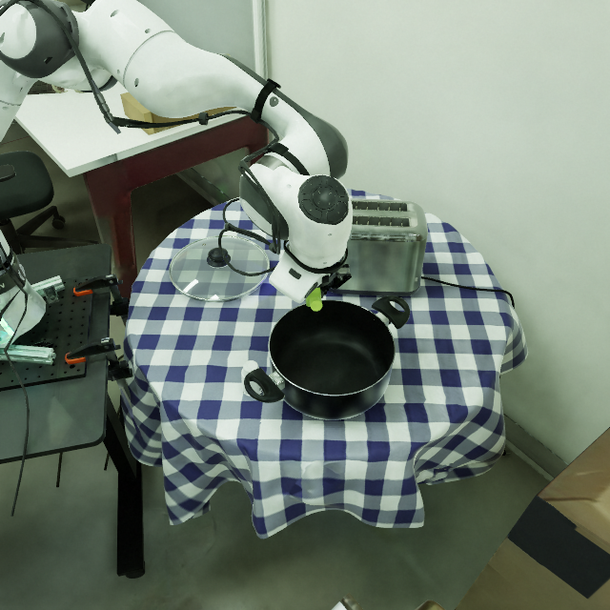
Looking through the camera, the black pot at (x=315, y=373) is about 1.1 m away.
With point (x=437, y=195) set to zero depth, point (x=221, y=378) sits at -0.5 m.
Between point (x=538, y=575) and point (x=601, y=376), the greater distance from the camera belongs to point (x=601, y=376).
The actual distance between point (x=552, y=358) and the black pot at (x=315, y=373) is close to 0.8 m.
